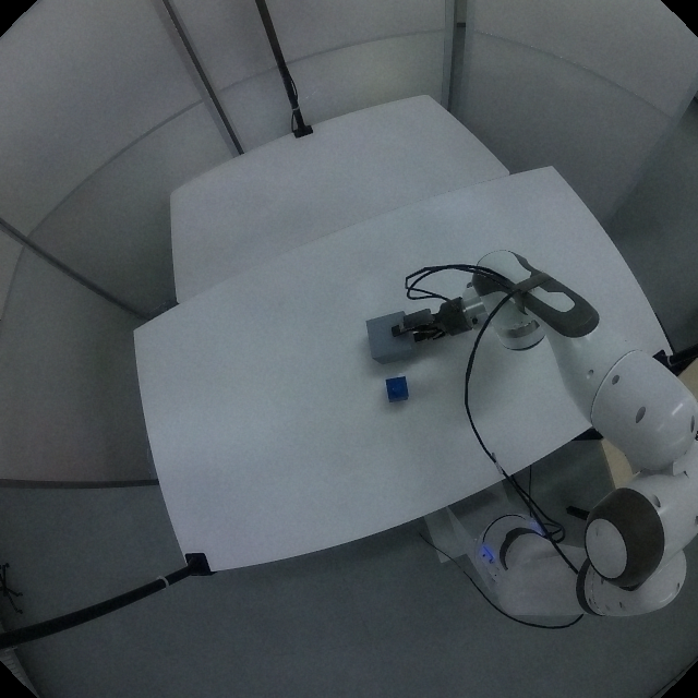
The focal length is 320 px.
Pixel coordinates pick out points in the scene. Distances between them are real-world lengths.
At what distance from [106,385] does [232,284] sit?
1.026m

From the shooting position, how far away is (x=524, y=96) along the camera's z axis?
96.5cm

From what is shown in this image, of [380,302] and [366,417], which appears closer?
[366,417]

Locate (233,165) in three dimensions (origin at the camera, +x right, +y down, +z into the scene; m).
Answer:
(-0.460, -0.735, 1.089)

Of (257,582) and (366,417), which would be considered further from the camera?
(257,582)

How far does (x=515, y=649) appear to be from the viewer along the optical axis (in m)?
1.013

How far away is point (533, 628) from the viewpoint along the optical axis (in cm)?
103.6

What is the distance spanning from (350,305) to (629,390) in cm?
67.9

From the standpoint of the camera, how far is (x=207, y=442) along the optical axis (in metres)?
0.789

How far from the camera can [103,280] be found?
52.14 inches

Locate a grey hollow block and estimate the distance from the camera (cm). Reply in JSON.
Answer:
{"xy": [378, 345], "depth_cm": 70.7}

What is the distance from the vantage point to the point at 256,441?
2.532 ft

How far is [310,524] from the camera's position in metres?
0.697

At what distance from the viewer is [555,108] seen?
3.028 ft

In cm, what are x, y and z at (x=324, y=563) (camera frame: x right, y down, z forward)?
(-11.9, 104.0, 132.3)

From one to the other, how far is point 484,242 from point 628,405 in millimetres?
709

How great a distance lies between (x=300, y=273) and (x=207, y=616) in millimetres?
1931

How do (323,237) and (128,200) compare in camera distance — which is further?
(128,200)
